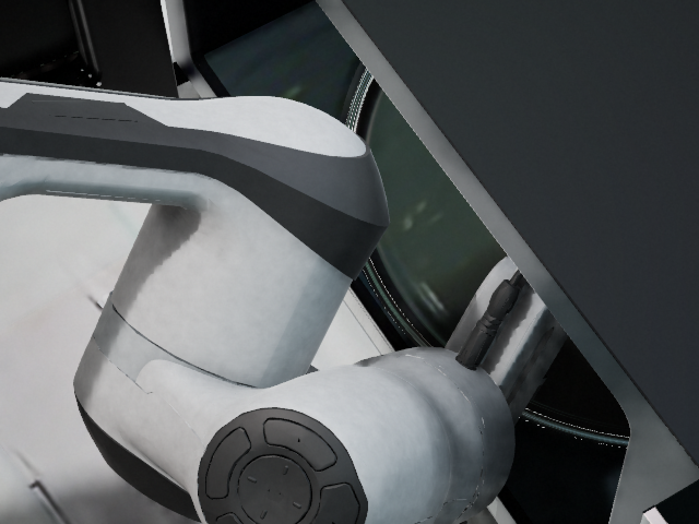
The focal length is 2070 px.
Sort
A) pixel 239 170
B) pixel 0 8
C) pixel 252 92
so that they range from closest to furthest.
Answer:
pixel 239 170
pixel 0 8
pixel 252 92

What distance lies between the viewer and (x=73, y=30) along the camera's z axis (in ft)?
3.954

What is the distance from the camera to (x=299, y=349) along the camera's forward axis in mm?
909

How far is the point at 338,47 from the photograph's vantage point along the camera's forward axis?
125.4 cm

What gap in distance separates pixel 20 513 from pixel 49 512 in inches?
0.66

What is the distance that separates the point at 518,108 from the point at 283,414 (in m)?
0.177

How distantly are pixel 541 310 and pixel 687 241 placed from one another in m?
0.125

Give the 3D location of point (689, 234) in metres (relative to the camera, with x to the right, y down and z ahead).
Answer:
(0.144, -0.012, 0.873)

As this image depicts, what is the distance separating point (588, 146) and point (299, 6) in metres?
0.410

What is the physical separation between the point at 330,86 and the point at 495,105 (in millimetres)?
342

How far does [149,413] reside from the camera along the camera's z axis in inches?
35.05

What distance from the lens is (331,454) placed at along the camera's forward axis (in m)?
0.836

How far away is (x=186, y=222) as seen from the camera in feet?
2.907

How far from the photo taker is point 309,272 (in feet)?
2.916

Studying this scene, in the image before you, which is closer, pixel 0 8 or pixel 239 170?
pixel 239 170

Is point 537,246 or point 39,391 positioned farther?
point 39,391

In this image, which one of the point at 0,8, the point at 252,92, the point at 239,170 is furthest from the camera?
the point at 252,92

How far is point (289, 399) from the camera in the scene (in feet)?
2.778

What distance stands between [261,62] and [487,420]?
372 mm

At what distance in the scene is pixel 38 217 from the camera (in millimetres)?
1263

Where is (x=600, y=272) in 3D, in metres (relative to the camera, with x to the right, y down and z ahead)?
(0.105, 0.004, 0.864)

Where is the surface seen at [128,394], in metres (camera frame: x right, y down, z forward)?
(-0.096, 0.058, 0.900)

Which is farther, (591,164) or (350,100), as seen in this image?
(350,100)
